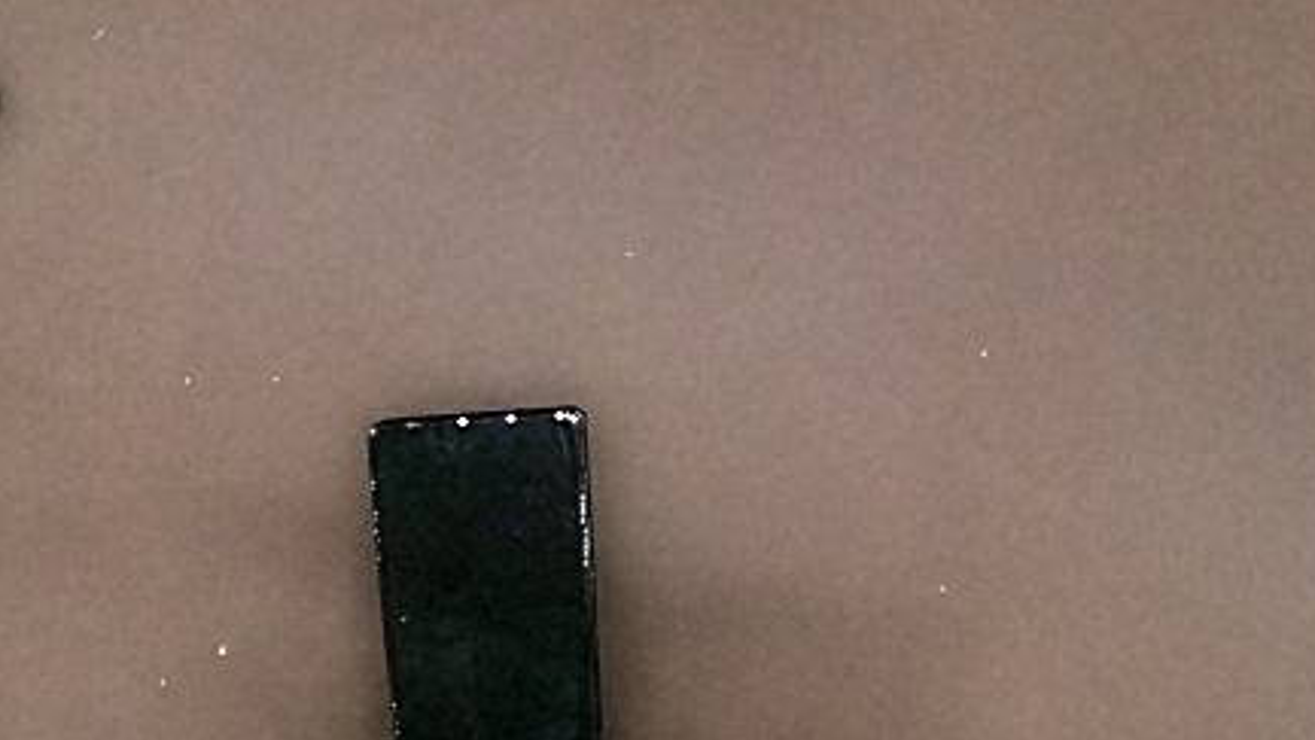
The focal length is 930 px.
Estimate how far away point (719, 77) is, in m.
0.284
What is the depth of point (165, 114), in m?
0.295
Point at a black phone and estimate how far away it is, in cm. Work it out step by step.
Location: (479, 674)
Edges: (384, 643), (599, 631)
Size in the image = sqrt((599 - 384)^2 + (643 - 631)^2) = 215 px
Real size ≈ 7.1 cm
Distance = focal length * real size / size in the image = 930 * 7.1 / 215 = 30.7 cm
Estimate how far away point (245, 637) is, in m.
0.320
